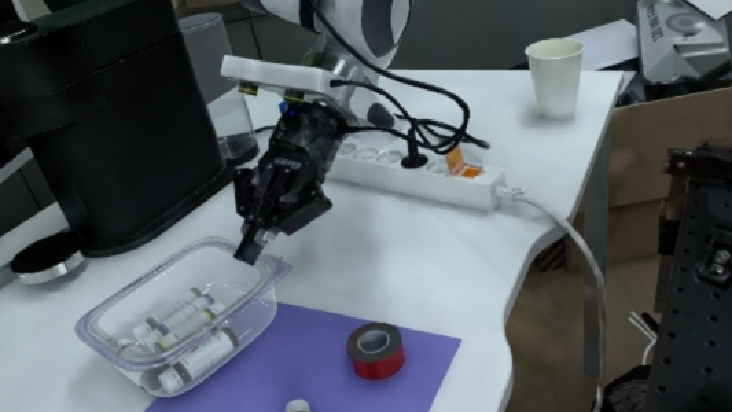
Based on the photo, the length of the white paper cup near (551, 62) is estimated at one hundred thirty-one millimetres.
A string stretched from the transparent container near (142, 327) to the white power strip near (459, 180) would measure four hundred five millimetres.
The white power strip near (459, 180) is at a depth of seven hundred eighty-eight millimetres.
